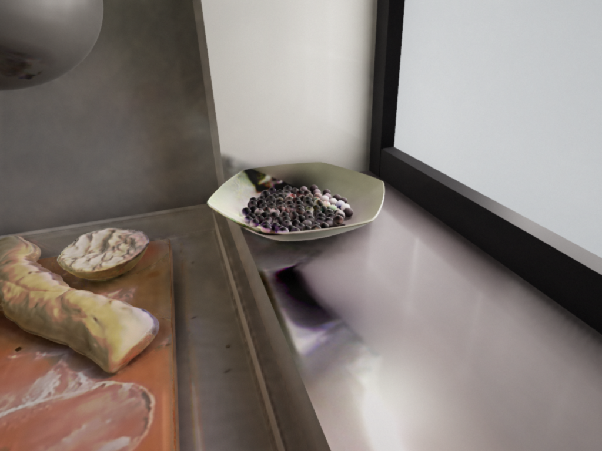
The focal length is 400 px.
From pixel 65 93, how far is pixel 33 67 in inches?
6.72

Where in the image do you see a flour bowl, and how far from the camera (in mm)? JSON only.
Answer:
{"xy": [116, 273], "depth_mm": 528}

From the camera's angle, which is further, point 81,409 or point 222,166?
point 222,166

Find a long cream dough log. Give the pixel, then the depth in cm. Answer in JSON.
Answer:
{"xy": [40, 289], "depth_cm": 46.5}

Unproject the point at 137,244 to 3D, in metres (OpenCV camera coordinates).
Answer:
(-0.224, 0.026, 0.551)

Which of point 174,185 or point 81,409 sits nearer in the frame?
point 81,409

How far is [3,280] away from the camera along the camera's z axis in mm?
478

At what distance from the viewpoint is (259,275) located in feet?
1.279

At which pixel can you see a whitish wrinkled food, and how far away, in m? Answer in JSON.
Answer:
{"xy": [93, 245], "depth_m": 0.572}

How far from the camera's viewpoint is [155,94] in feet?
1.976

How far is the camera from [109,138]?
0.610 metres

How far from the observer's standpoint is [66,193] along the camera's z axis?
62.6 cm

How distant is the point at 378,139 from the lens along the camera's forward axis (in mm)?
587

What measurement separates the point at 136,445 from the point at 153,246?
0.339 metres

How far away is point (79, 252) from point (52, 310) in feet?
0.440

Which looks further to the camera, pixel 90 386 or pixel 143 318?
pixel 143 318

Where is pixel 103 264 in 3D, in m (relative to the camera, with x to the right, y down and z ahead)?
(-0.250, 0.050, 0.510)

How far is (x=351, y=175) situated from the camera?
0.543 meters

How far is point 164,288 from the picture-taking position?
1.723 ft

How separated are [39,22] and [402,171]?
43.2 centimetres
